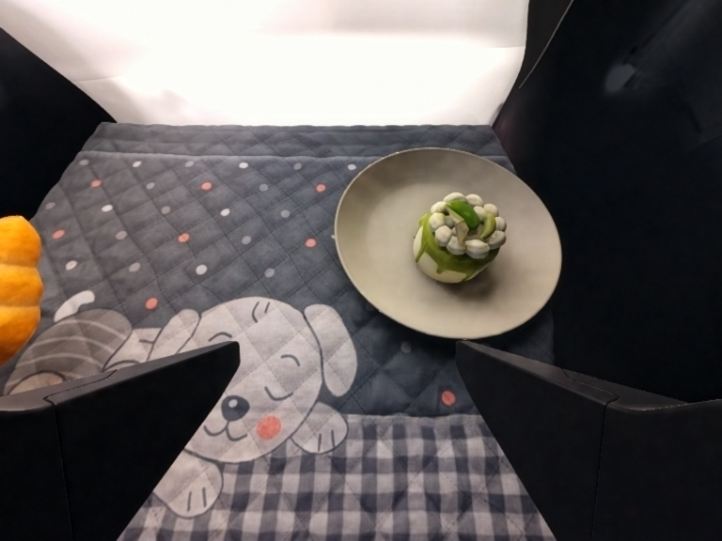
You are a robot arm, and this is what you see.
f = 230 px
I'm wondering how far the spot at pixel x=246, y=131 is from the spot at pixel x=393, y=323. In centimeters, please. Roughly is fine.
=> Roughly 30 centimeters
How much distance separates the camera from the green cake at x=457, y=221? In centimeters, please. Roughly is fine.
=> Roughly 16 centimeters
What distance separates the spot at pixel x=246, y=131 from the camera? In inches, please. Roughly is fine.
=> Roughly 12 inches
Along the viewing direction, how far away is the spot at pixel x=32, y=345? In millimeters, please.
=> Roughly 188 millimeters
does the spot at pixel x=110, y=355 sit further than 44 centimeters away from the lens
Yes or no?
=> No
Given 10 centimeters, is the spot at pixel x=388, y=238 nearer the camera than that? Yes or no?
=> No
